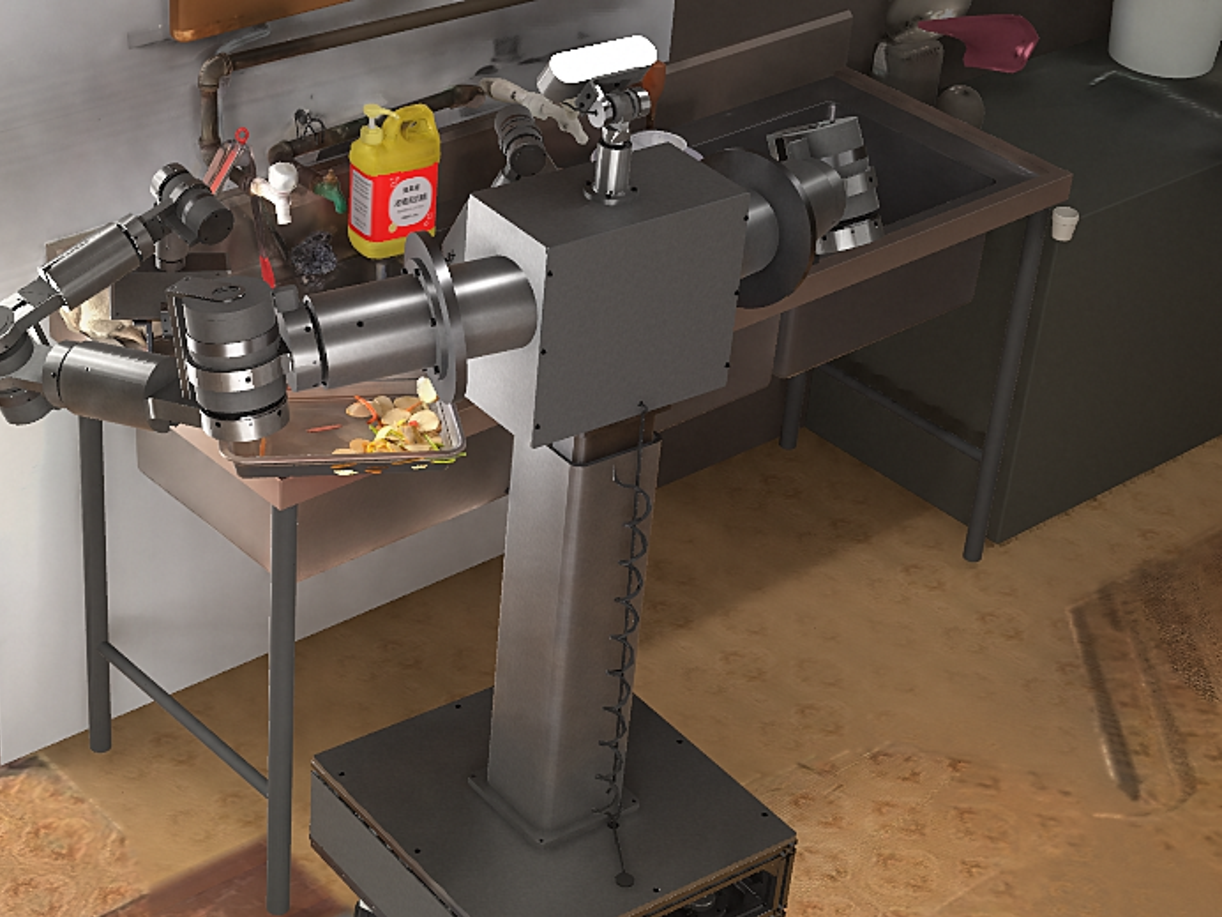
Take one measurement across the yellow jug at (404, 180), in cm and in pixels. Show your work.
True size ≈ 14.4 cm
Endpoints: (349, 179), (437, 182)
Size in pixels = √((437 − 349)² + (182 − 179)²) = 88 px
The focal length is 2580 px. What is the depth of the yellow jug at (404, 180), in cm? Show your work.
Depth = focal length × true size ÷ size in pixels = 2580 × 14.4 ÷ 88 = 422.2 cm
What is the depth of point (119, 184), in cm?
399.9
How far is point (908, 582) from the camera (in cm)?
508.9
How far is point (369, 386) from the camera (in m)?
3.847
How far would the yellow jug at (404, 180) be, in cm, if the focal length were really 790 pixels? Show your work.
Depth = focal length × true size ÷ size in pixels = 790 × 14.4 ÷ 88 = 129.3 cm
